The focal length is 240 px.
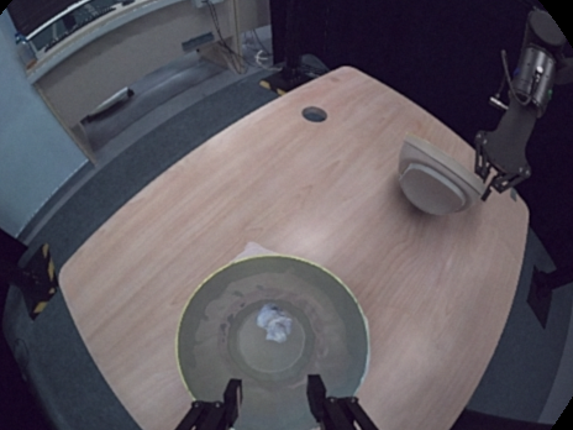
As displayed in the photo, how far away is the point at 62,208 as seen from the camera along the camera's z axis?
94.7 centimetres

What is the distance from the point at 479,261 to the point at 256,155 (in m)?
0.418

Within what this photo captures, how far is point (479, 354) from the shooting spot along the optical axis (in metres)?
0.233

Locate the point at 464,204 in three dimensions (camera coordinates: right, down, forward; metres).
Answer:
(0.229, -0.015, 0.245)

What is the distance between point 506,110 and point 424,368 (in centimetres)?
34.9

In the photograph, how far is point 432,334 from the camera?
252mm

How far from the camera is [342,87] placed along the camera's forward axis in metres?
0.480

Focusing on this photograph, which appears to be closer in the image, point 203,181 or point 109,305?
point 109,305

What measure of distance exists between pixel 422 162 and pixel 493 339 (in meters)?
0.312

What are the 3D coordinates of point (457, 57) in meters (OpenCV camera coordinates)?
(0.904, -0.827, 0.823)

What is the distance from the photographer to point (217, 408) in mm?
84

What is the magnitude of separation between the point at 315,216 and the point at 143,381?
12.64 inches

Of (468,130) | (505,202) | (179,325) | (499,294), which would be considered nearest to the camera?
(179,325)

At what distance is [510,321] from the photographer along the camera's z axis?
769 millimetres

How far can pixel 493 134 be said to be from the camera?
207 millimetres

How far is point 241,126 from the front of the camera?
0.401 metres

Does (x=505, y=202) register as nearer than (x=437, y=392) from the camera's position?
No
